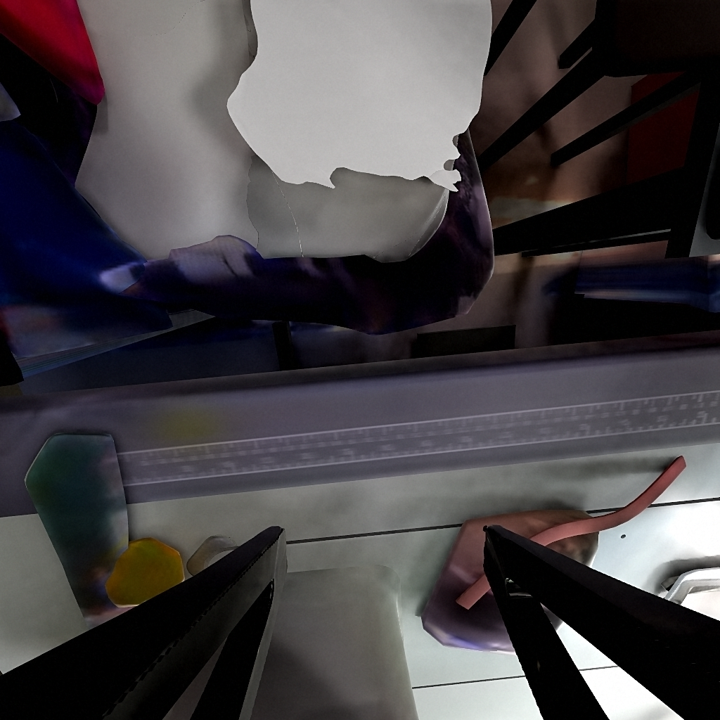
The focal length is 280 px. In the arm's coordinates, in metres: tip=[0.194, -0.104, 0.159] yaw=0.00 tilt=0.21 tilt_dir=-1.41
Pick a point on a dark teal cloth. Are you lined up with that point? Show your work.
Dark teal cloth: at (64, 485)
Where the gripper would land: (366, 408)
Offset right in the image ≈ -0.181 m
Offset up in the image ≈ -0.041 m
Image right, in the arm's axes = (cos(yaw), sin(yaw)) = (cos(0.00), sin(0.00)) = (1.000, 0.000)
Image up, in the arm's axes = (-sin(yaw), cos(yaw)) = (0.000, 1.000)
Move = offset right × image right + offset up × image up = -0.181 × (1.000, 0.000) + (-0.041) × (0.000, 1.000) = (-0.181, -0.041) m
New position = tip + move = (0.194, -0.104) + (-0.181, -0.041) = (0.013, -0.145) m
Length of the move = √((-0.181)² + (-0.041)²) = 0.186 m
Lined up (within 0.02 m)? 0.186 ≥ 0.02, so no
